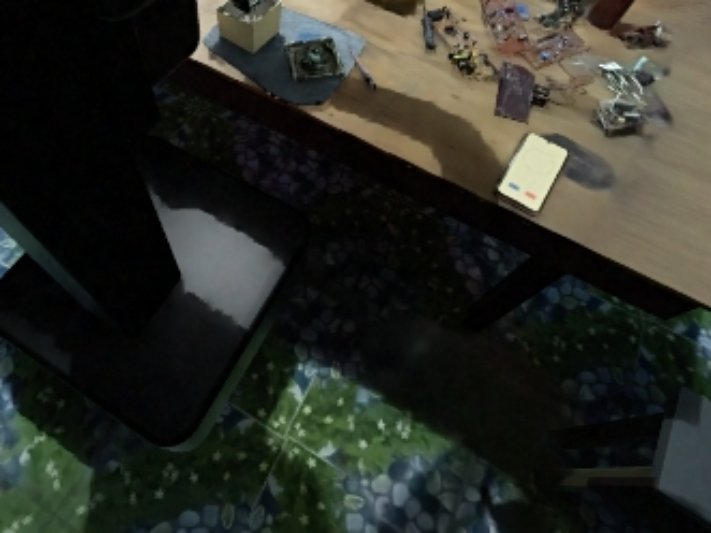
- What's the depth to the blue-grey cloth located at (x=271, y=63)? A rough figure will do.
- 0.86 metres
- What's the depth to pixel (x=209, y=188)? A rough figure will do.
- 1.18 metres
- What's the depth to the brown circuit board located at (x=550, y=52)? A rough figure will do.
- 0.99 metres
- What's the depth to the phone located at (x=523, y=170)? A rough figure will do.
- 0.85 metres
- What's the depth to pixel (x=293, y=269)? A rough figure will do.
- 1.16 metres
